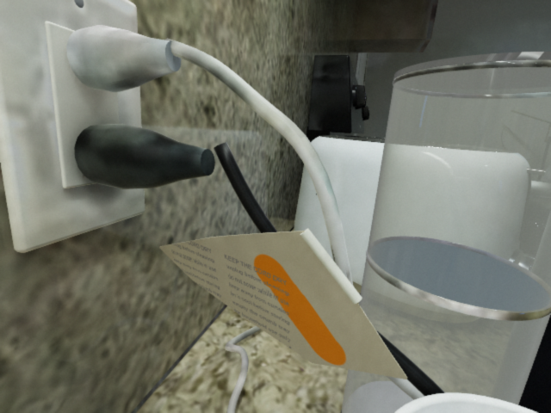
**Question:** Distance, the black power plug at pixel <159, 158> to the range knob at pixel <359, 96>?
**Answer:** Approx. 23.4 inches.

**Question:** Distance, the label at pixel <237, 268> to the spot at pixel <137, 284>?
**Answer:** Approx. 3.4 inches.

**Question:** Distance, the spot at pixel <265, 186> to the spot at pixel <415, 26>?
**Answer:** Approx. 46.4 inches.

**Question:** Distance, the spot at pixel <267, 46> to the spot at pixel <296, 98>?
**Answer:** Approx. 6.5 inches.

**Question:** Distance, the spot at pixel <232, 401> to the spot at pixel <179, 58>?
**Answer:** Approx. 8.6 inches.

